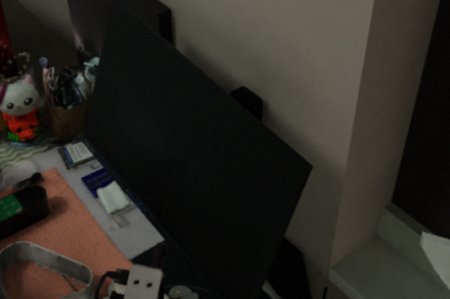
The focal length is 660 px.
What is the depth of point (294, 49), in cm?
110.1
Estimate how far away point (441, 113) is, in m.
1.130
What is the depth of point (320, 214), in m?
1.255
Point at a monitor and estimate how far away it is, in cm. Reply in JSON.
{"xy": [192, 198], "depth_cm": 114.7}
